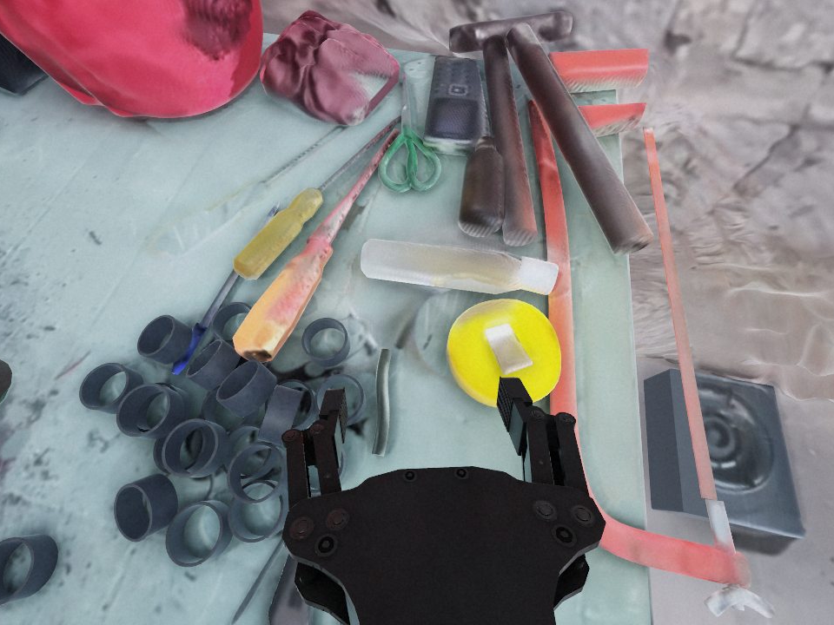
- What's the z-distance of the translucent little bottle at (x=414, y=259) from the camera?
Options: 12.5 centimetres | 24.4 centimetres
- 24.4 centimetres
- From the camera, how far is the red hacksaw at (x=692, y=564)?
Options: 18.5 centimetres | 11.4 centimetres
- 18.5 centimetres
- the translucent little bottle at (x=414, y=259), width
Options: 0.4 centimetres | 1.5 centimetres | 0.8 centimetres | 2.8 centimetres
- 2.8 centimetres
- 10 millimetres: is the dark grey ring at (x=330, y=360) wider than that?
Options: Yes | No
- Yes
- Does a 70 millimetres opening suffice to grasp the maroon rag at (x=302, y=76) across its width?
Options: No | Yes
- No
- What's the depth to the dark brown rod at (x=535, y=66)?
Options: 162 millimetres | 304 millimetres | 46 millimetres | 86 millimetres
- 304 millimetres
